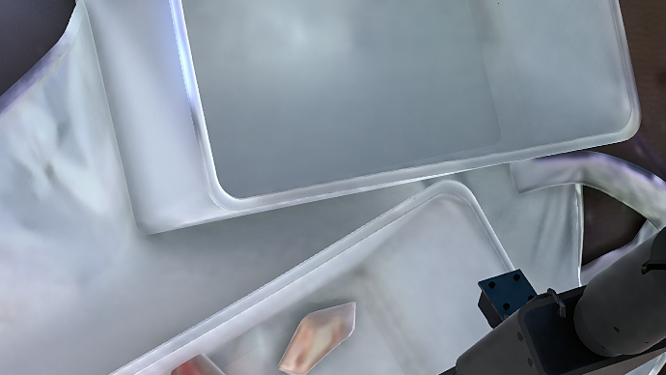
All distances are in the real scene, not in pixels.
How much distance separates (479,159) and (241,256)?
153 millimetres

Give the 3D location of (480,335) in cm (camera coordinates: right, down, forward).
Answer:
(8.9, 8.9, 212.7)

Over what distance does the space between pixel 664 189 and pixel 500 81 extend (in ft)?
0.427

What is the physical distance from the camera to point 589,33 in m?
2.197

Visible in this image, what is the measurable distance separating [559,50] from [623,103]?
0.192 ft

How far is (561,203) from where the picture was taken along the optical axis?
2.233 m

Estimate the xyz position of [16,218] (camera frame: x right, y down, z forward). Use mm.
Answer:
(-178, 18, 1987)

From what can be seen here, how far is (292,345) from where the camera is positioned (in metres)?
2.111

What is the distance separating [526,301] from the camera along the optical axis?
6.327 ft

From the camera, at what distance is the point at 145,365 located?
195.1cm

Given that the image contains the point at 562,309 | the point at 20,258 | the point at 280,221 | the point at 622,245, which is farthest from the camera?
the point at 622,245

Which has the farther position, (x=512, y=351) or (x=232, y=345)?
(x=232, y=345)

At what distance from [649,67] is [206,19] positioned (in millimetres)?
336

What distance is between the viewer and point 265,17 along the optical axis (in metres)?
2.162

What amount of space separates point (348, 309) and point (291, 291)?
0.284 feet

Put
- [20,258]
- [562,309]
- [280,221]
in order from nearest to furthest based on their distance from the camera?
1. [562,309]
2. [20,258]
3. [280,221]

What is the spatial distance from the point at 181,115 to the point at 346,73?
8.09 inches

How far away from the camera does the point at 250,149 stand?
2.138 metres

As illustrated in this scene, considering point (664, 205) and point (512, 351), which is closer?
point (512, 351)

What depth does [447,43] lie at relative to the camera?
2.230m

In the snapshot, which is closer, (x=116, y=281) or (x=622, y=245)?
(x=116, y=281)

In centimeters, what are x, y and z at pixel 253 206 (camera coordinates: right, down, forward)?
(-4.5, 1.1, 200.1)

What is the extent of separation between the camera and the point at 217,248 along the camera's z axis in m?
2.095
